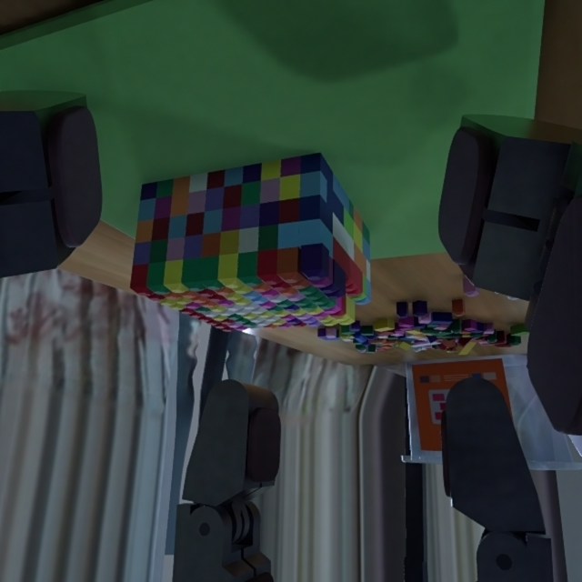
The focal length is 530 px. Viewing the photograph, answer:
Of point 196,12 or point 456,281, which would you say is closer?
point 196,12

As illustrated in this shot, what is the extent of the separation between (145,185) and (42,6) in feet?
0.293

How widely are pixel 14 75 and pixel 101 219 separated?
0.109 meters

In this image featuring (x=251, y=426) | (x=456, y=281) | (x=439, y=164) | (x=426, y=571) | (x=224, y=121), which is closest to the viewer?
(x=224, y=121)

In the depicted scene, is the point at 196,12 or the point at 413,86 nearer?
the point at 196,12

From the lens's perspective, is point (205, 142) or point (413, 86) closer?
point (413, 86)

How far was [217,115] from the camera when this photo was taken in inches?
6.91

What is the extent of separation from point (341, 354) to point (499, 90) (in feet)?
1.679

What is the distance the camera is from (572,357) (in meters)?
0.067

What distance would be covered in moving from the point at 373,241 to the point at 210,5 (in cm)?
16.7

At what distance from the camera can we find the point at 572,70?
0.157 m

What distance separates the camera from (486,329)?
0.463 m

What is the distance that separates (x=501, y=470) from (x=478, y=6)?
5.68 inches

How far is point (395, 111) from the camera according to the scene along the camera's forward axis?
0.171 metres

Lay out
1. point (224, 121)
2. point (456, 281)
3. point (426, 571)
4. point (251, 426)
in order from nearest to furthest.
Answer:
point (224, 121), point (251, 426), point (456, 281), point (426, 571)

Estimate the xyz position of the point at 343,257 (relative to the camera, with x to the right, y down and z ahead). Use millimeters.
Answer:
(21, -14, 214)

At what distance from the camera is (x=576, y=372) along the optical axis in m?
0.065

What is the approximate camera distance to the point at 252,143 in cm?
19.1

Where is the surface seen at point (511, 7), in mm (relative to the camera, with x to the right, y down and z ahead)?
(54, -70, 129)

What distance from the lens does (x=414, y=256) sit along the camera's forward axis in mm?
313

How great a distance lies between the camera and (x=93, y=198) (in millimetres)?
132

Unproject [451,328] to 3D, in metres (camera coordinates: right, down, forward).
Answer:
(0.139, 0.033, 0.454)

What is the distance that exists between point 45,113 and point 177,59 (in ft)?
0.186
